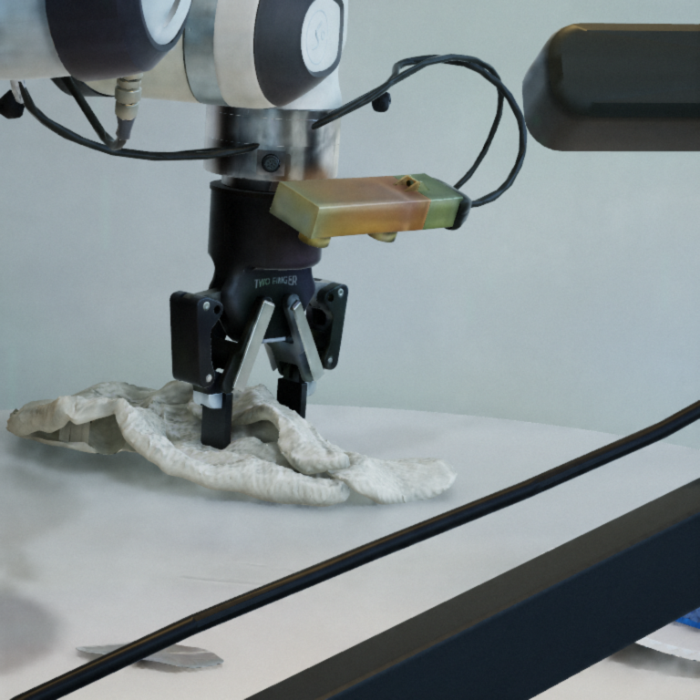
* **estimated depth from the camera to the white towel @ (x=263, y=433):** 1.61 m.
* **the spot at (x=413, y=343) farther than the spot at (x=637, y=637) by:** 1.38 m.
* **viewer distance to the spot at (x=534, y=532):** 1.52 m.
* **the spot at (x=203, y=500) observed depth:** 1.56 m.
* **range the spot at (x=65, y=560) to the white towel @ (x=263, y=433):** 0.23 m.
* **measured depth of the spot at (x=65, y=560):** 1.41 m.
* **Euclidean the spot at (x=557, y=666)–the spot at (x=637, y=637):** 0.03 m.
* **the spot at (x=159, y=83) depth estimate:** 1.48 m.
